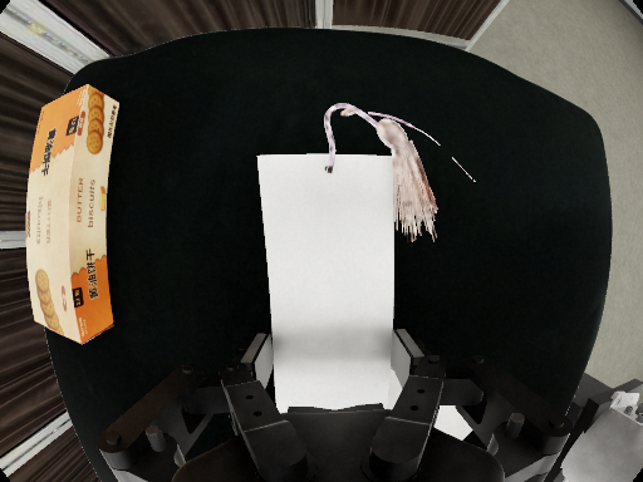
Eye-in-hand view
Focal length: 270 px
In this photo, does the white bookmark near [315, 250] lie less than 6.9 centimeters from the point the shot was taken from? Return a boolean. false
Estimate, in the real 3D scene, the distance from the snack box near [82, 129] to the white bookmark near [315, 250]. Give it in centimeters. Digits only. 22.5
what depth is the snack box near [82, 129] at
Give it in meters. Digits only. 0.153
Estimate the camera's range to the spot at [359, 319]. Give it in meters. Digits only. 0.141
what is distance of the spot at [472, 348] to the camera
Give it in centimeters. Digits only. 20.2
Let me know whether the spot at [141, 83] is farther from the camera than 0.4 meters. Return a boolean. false
